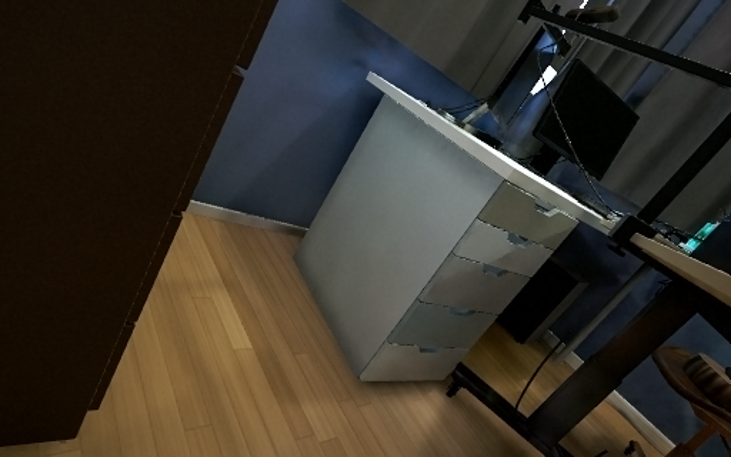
Input: Give me the depth of the desk drawer seen at [441, 329]. Give it in feet.
Output: 3.9 ft
Input: I want to know how far the brown chair seen at [671, 363] is from the camera. Give it in feet.
Output: 4.6 ft
Input: The desk drawer seen at [441, 329] and the brown chair seen at [671, 363]: distance (feet)?
Output: 2.9 ft
Input: Which one is more distant from the lens: point [387, 122] or point [113, 269]?
Output: point [387, 122]
